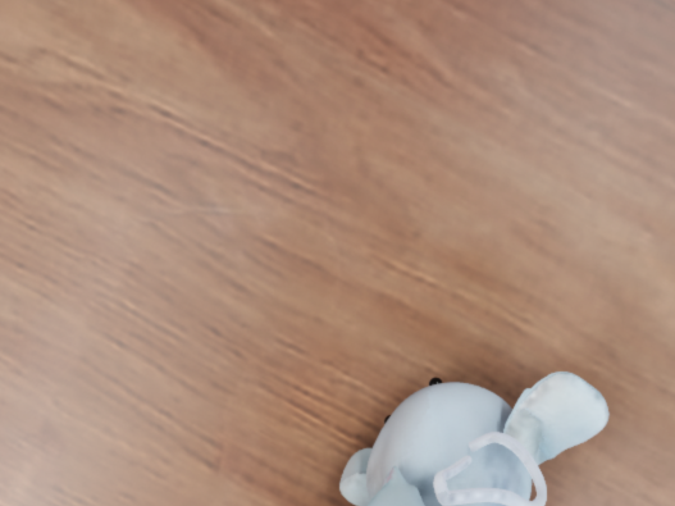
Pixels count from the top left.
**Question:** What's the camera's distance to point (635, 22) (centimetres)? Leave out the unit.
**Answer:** 15.4

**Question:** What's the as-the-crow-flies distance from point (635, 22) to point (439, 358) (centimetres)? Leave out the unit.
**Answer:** 10.6

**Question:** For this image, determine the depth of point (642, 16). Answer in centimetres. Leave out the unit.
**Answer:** 15.3

